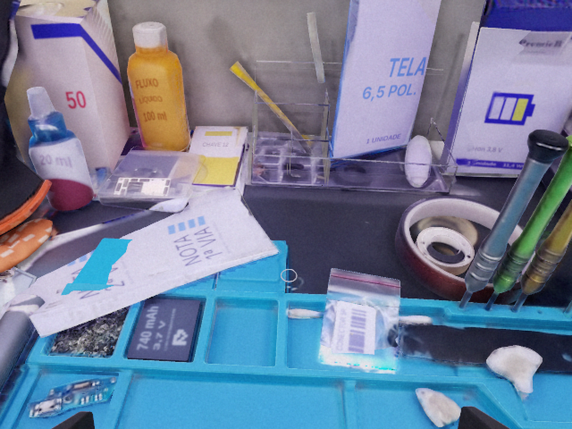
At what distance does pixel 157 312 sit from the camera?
0.23 meters

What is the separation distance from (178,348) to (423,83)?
0.28 m

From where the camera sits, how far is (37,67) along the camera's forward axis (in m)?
0.29

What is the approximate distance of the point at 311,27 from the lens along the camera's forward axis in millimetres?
301

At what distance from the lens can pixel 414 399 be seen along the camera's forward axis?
0.21 metres

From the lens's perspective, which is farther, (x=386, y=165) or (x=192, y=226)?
(x=386, y=165)

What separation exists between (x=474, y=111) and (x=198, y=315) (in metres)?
0.25

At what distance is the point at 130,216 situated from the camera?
1.010 ft

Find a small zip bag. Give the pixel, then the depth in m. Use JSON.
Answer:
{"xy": [364, 307], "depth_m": 0.239}

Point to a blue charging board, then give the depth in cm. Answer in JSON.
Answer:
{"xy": [81, 388], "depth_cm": 20.5}

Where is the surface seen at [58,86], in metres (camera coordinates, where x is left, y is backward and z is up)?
(0.160, -0.297, 0.090)

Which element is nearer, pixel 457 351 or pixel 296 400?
pixel 296 400

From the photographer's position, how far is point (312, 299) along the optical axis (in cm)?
24.3

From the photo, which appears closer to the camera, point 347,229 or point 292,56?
point 347,229

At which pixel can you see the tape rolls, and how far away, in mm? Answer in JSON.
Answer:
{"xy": [425, 274], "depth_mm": 263}

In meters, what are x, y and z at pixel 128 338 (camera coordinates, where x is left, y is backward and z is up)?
(0.082, -0.220, -0.065)

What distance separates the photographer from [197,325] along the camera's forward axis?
235mm

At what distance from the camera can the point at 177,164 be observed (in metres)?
0.34

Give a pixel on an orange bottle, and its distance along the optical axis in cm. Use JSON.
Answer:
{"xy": [155, 125], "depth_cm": 34.5}

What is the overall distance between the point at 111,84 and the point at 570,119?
358 mm

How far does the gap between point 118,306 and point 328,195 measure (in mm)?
177

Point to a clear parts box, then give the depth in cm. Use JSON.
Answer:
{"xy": [138, 180], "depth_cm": 32.4}
